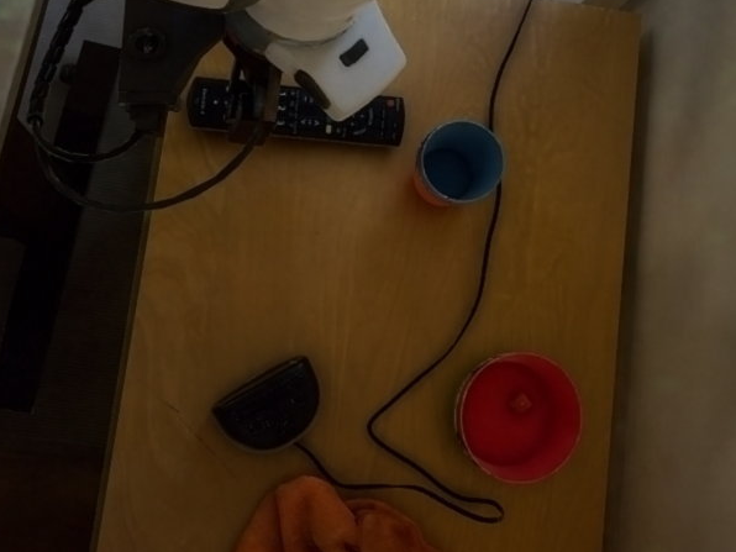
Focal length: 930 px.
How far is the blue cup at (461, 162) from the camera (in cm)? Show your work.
Physical span ≈ 7.8 cm
Edge pixels: (443, 199), (481, 124)
Span in the image = sqrt((481 - 443)^2 + (199 - 124)^2) = 84 px
Distance from the camera = focal length * physical span / span in the image = 930 * 7.8 / 84 = 86.4 cm
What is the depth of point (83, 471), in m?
1.564
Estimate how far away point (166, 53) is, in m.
0.585
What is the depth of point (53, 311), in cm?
146.2
